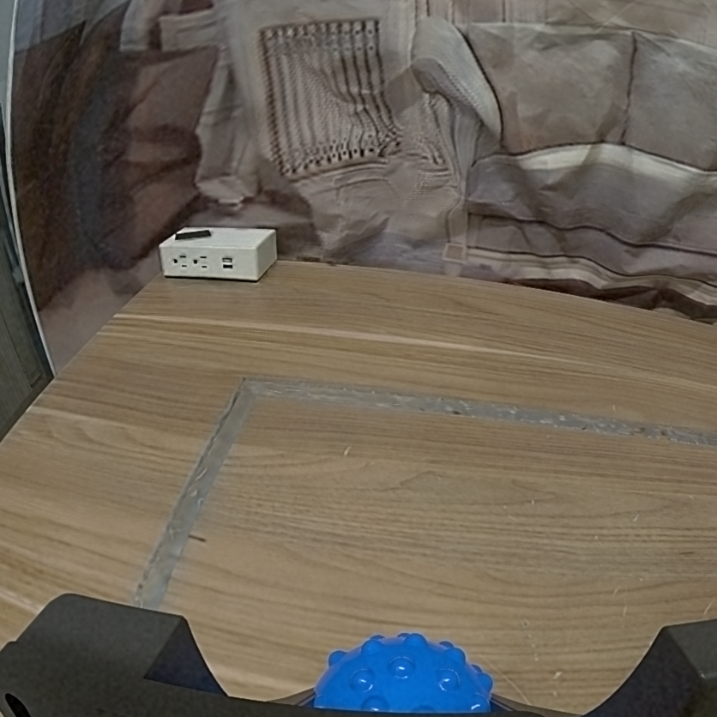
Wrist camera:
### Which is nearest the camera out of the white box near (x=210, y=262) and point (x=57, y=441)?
Point (x=57, y=441)

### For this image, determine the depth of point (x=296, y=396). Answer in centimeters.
41.0cm

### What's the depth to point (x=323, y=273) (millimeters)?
615mm

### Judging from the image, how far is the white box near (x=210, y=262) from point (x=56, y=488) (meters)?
0.346m

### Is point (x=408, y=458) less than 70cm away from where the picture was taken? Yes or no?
Yes

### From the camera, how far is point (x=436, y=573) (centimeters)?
27.1cm

